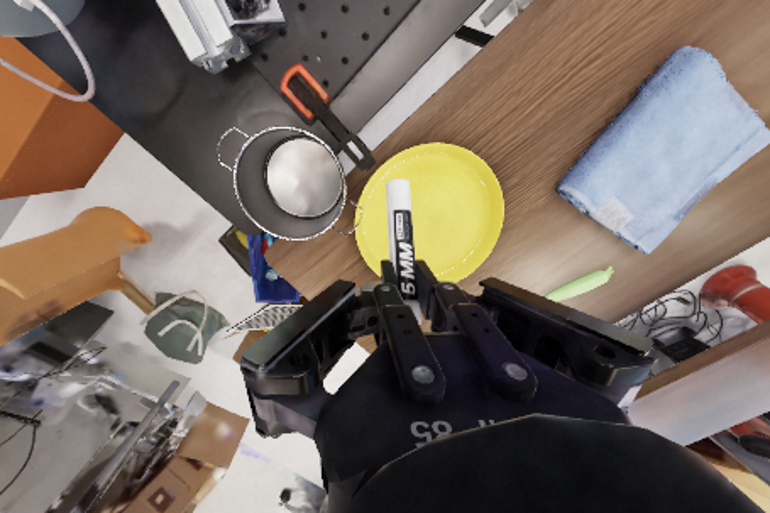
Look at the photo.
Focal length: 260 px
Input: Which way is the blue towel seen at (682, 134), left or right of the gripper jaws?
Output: right
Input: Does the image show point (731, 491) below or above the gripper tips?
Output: Below.
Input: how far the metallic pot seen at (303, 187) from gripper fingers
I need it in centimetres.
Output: 17.7
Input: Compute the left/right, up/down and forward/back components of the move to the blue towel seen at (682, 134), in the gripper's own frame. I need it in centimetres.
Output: right 33.2, up 9.0, forward 15.5
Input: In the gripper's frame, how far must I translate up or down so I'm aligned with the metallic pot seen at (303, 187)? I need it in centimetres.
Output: up 3.6
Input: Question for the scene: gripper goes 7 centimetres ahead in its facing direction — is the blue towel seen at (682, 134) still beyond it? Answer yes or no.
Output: Yes.
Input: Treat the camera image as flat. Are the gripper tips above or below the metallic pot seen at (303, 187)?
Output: Below.
